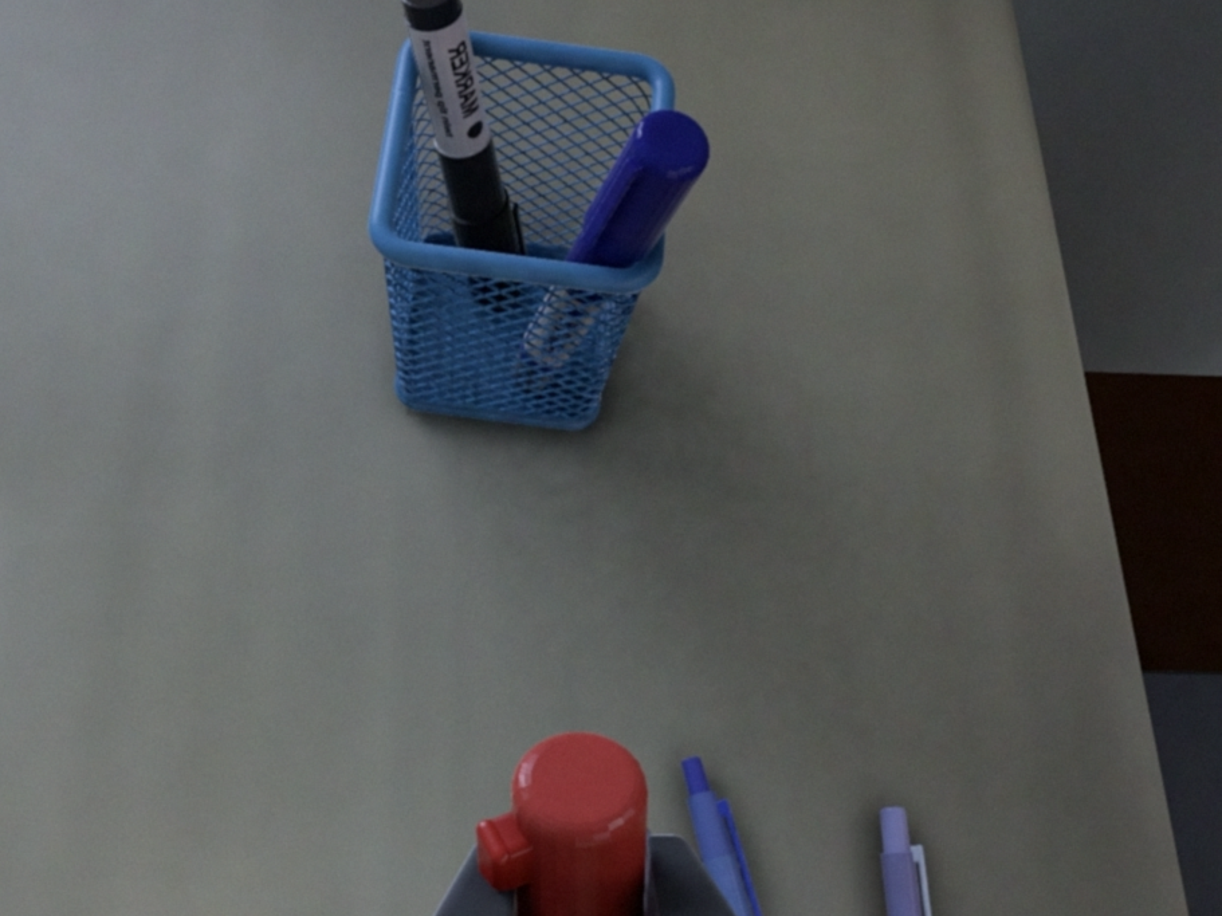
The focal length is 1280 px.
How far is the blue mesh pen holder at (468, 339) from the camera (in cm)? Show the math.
Real size ≈ 12.0 cm
Edge pixels: (493, 420), (541, 40)
Size in the image = sqrt((541 - 493)^2 + (420 - 40)^2) = 383 px
Distance = focal length * real size / size in the image = 1280 * 12.0 / 383 = 40.1 cm
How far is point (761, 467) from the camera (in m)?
0.426
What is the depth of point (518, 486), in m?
0.417
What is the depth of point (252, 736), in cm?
38.0
